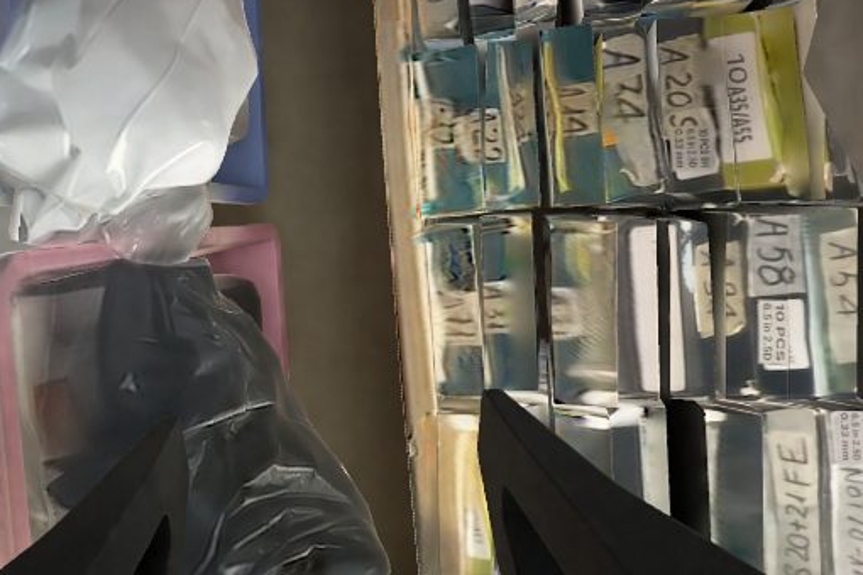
1. Should the TCP slide left or right to align with the spot at pixel [740, 68]?
right
2. Tell me the along-axis distance from the gripper's tips to the spot at pixel [740, 68]. (Unit: inches) Leave out the unit.
9.9
